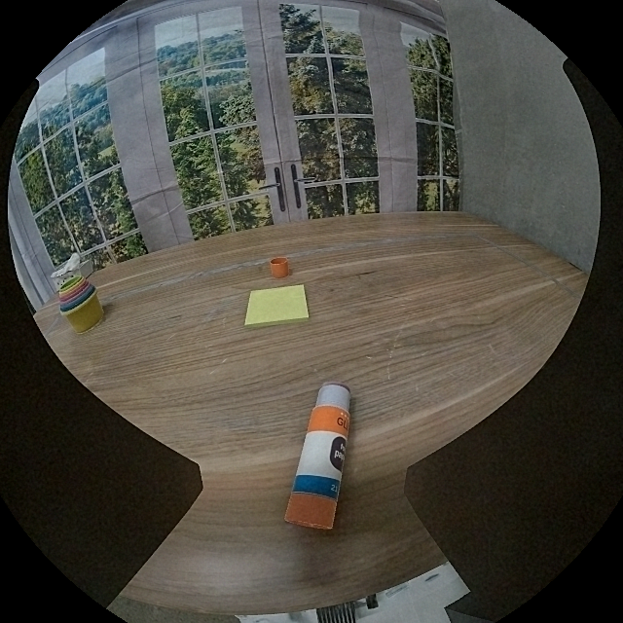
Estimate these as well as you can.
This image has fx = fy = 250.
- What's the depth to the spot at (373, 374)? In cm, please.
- 21.3 cm
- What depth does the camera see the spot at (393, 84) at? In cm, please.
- 50.2 cm
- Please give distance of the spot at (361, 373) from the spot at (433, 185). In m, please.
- 0.824 m
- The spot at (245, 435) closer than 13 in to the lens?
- Yes
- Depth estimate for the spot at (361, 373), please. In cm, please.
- 21.6 cm
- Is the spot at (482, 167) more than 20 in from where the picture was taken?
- Yes
